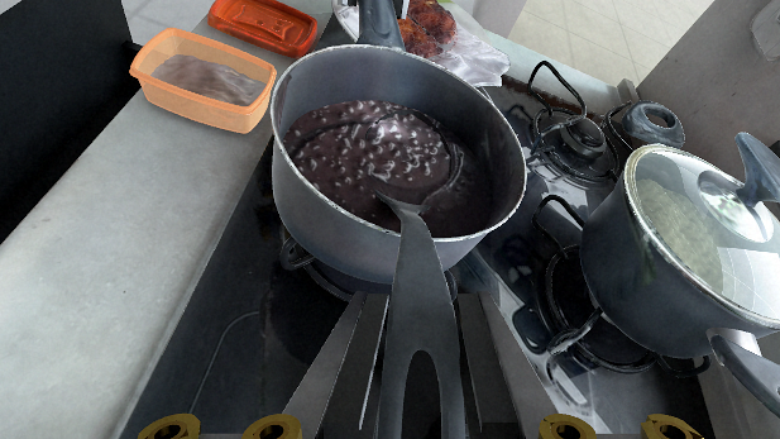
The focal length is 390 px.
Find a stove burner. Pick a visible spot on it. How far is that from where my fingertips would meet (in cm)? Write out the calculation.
Where the fingertips would meet: pixel (422, 319), depth ≈ 14.5 cm
Stove burner: pixel (569, 138), depth ≈ 51.0 cm
Ahead = object depth - fingertip depth = 51.0 - 14.5 = 36.5 cm
Right of the fingertips ≈ 19.0 cm
Down from the fingertips ≈ -18.0 cm
Distance = sqrt(ahead^2 + right^2 + down^2) = sqrt(36.5^2 + 19.0^2 + (-18.0)^2) = 44.9 cm
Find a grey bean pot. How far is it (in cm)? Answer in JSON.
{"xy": [359, 239], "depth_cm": 21.5}
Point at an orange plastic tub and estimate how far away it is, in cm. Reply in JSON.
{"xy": [180, 84], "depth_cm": 36.0}
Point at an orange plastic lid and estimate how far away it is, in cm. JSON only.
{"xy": [243, 18], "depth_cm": 45.0}
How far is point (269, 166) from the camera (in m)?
0.360
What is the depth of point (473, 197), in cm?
29.3
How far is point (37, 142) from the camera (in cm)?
50.1
